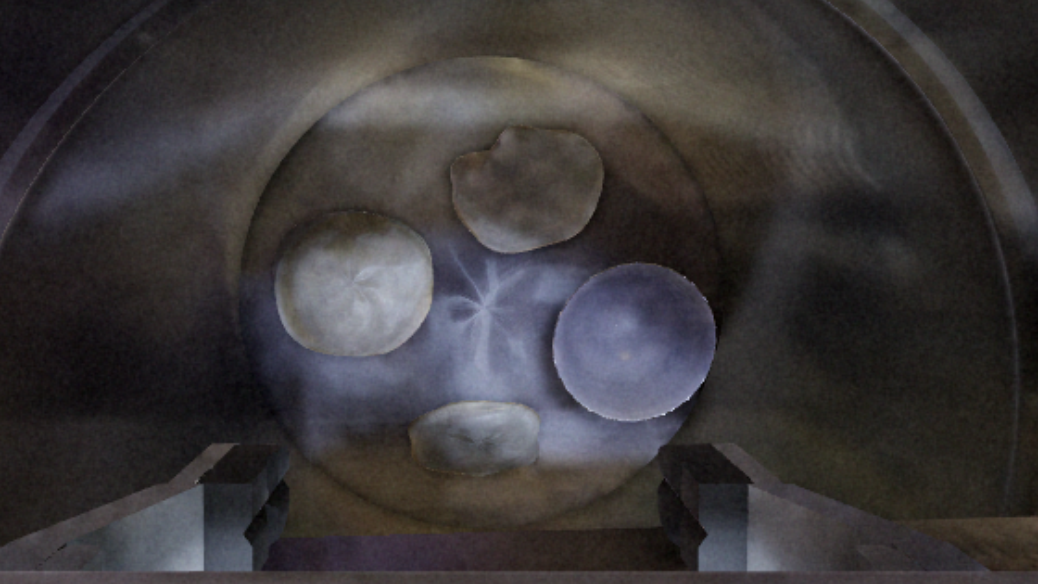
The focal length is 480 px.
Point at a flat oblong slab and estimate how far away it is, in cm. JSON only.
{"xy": [481, 429], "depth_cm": 45.8}
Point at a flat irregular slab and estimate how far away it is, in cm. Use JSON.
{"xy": [510, 204], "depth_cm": 43.0}
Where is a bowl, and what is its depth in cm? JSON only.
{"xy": [660, 340], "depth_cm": 45.4}
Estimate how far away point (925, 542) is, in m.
0.064
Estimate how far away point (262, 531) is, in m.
0.086
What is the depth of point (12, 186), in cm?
17.5
